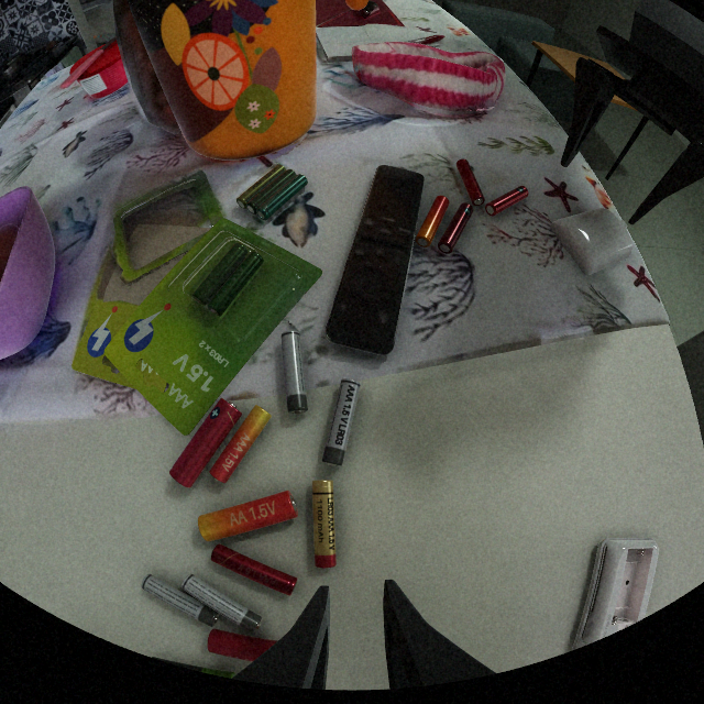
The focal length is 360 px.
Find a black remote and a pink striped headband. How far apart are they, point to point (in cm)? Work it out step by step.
Black remote: pixel (371, 327), depth ≈ 19.2 cm
Pink striped headband: pixel (432, 88), depth ≈ 25.6 cm
Offset in the image plane ≈ 22.8 cm
Depth offset = 25.6 − 19.2 = 6.4 cm
Distance = √(offset in the image plane² + depth offset²) = √(22.8² + 6.4²) = 23.7 cm
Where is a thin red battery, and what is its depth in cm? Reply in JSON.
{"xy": [245, 564], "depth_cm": 14.7}
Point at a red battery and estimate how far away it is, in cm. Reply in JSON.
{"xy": [472, 182], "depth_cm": 23.3}
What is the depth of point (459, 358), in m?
0.20
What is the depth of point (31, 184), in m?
0.27
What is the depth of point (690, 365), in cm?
43.3
